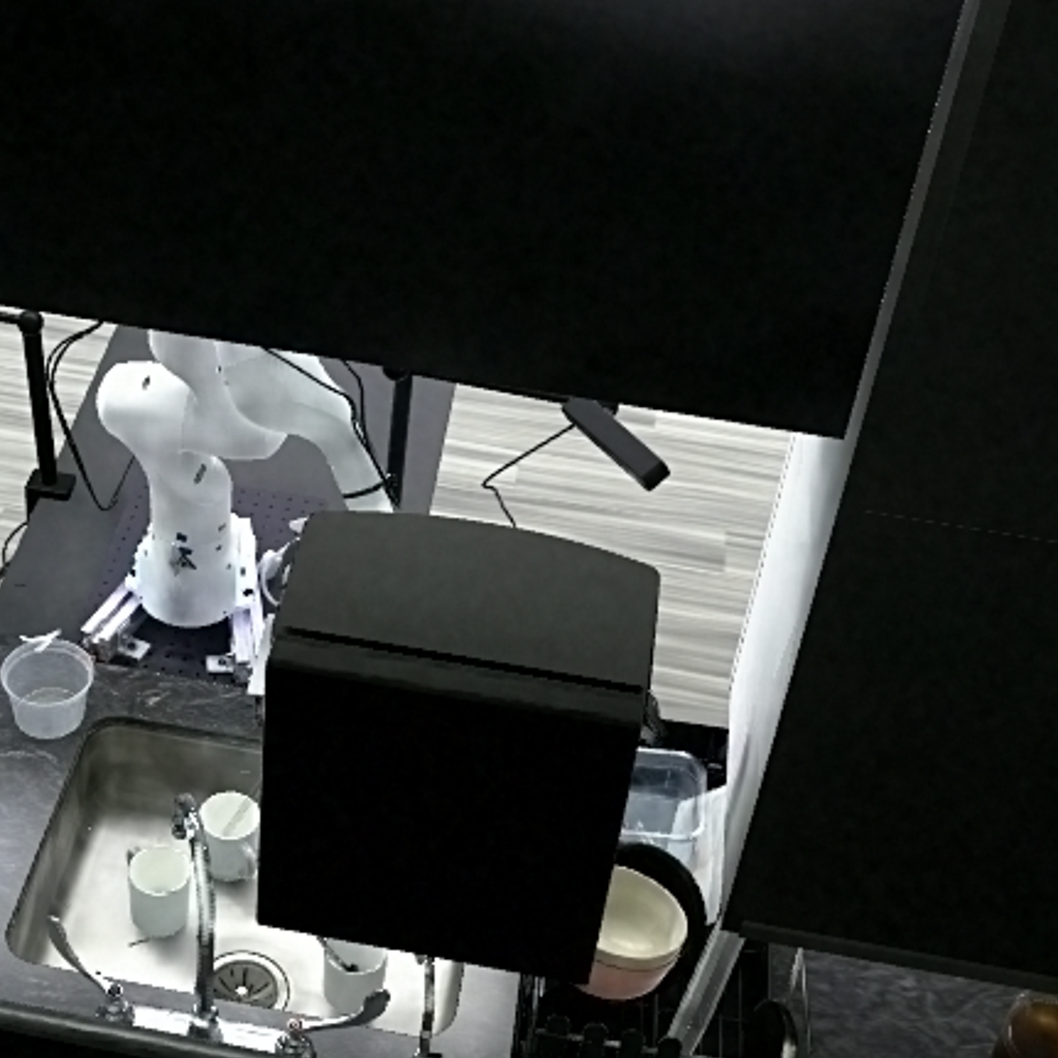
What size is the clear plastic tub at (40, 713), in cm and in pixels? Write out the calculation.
True size: about 13.1 cm
Opposite edges: (46, 638), (46, 738)
Size in pixels = 738 - 638 = 100 px
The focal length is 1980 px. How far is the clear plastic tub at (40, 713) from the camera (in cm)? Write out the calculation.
Distance = focal length * true size / size in pixels = 1980 * 13.1 / 100 = 259.4 cm
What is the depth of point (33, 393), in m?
2.96
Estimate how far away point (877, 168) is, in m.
1.29
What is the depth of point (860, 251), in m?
1.33
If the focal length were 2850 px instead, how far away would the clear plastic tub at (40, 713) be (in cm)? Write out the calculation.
Distance = focal length * true size / size in pixels = 2850 * 13.1 / 100 = 373.4 cm
